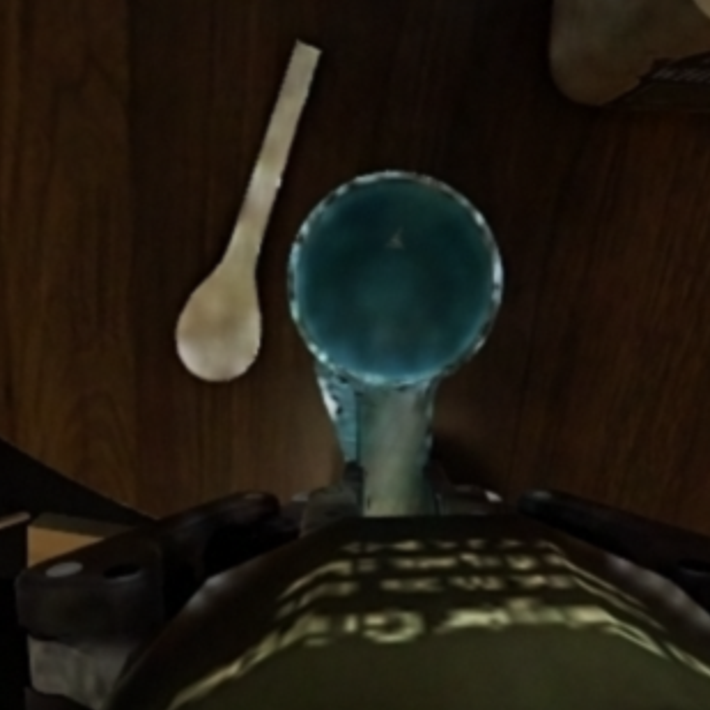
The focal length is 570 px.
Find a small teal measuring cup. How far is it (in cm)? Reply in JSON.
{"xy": [423, 286], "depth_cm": 19.5}
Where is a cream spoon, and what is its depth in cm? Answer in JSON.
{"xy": [224, 304], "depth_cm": 26.3}
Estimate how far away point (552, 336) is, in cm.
27.0
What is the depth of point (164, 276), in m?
0.26
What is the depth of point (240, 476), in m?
0.29
